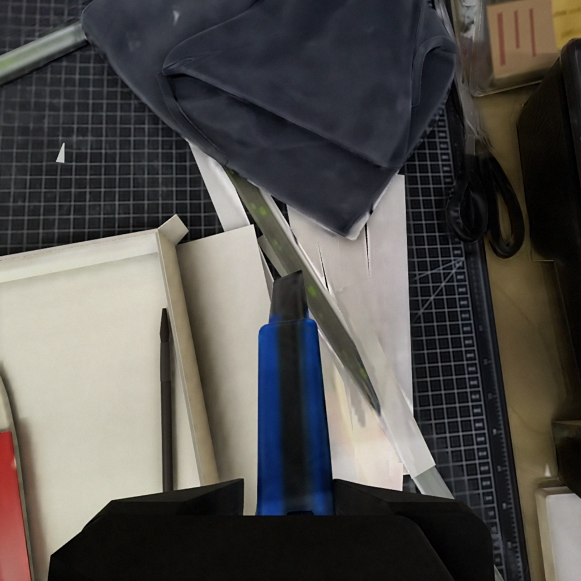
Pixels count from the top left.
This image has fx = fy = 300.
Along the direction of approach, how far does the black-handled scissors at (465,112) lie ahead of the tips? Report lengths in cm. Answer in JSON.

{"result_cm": 8.4}

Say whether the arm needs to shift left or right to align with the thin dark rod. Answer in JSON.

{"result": "left"}

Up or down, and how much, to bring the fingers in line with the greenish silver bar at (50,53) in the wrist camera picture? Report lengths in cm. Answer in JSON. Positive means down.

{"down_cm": -27.7}

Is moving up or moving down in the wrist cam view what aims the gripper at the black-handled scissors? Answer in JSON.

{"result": "up"}

